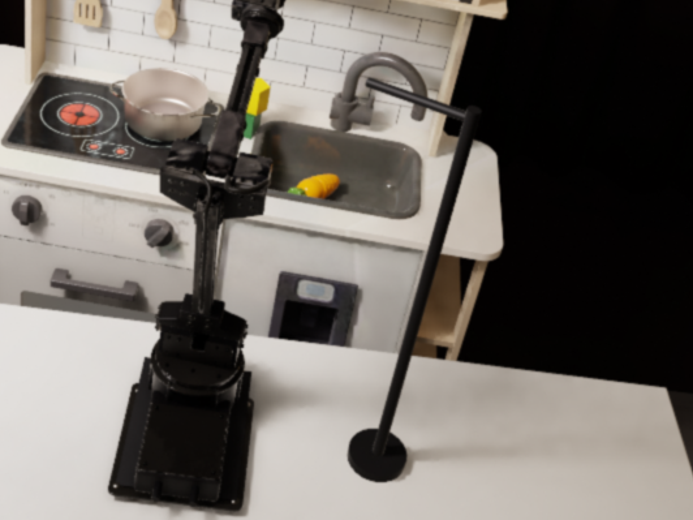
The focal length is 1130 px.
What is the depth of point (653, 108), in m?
2.535
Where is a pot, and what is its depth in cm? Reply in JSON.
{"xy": [169, 119], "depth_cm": 154.6}
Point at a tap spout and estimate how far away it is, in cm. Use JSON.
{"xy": [371, 60], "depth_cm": 160.2}
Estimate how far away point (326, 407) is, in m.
1.384
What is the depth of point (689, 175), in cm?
265.6
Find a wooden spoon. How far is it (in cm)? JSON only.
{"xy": [166, 25], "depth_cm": 163.2}
